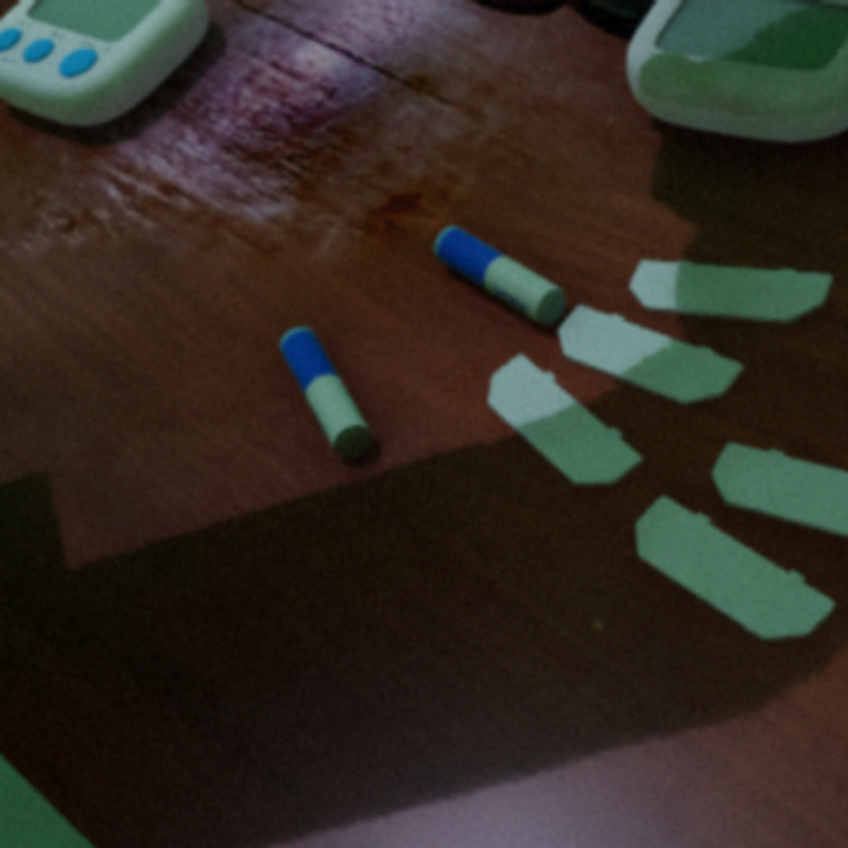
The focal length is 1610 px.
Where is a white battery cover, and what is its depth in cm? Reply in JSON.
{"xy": [724, 296], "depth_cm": 40.7}
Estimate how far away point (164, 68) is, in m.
0.53
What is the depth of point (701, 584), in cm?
35.7
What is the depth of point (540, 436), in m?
0.40
